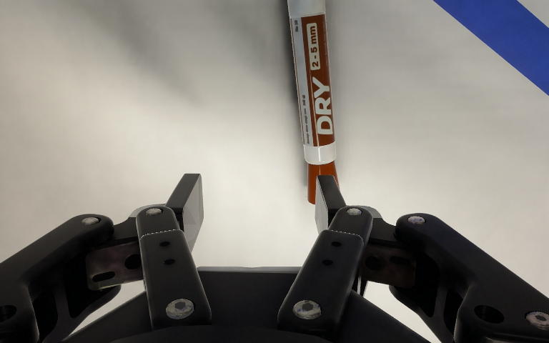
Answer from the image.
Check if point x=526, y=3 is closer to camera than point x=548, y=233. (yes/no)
Yes
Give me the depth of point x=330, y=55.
224 mm
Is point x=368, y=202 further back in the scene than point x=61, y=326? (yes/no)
Yes
